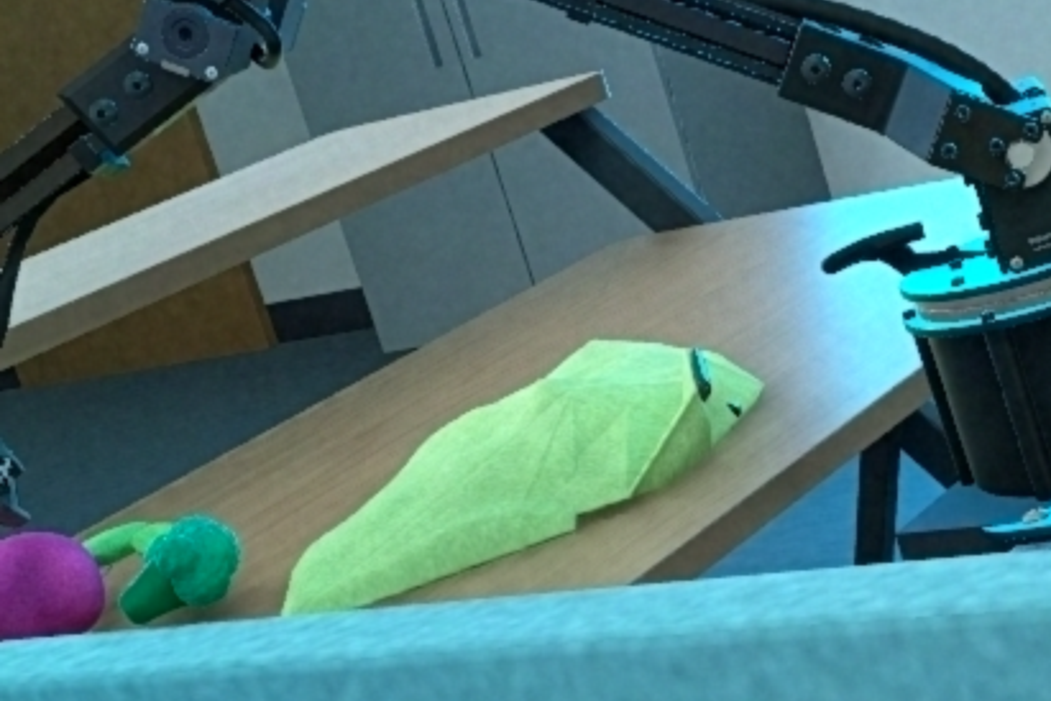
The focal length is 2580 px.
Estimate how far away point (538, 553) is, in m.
0.987
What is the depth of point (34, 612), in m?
1.042
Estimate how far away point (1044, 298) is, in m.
0.794
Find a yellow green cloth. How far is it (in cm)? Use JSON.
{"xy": [650, 402], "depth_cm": 108.0}
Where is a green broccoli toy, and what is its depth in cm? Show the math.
Pixel: (180, 574)
Edges: (160, 616), (215, 522)
Apparent size = √((215 - 160)² + (616 - 522)²) = 109 px
Actual size ≈ 4.4 cm
Depth = focal length · actual size / apparent size = 2580 · 4.4 / 109 = 104.1 cm
